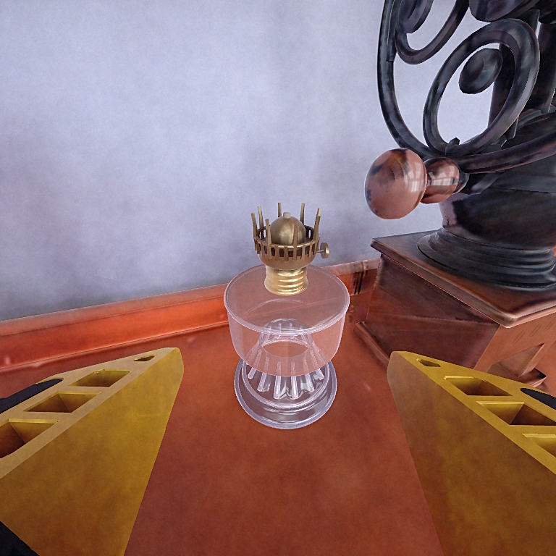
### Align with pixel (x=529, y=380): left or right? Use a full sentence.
For alignment with pixel (x=529, y=380), the direction of travel is right.

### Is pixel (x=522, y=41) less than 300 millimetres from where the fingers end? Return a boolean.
true

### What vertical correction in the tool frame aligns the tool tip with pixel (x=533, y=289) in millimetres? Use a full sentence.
To bring the jaws onto pixel (x=533, y=289) vertically in the wrist view, the gripper should travel 16 millimetres up.

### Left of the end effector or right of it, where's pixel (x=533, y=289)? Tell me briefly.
In this image, pixel (x=533, y=289) sits on the gripper's right.

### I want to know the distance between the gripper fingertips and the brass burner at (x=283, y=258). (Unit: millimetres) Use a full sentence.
The gap from the gripper tips to the brass burner at (x=283, y=258) is around 43 millimetres.

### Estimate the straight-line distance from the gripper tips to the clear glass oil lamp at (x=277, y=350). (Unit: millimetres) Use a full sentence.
The gap between the jaw tips and the clear glass oil lamp at (x=277, y=350) is about 14 millimetres.

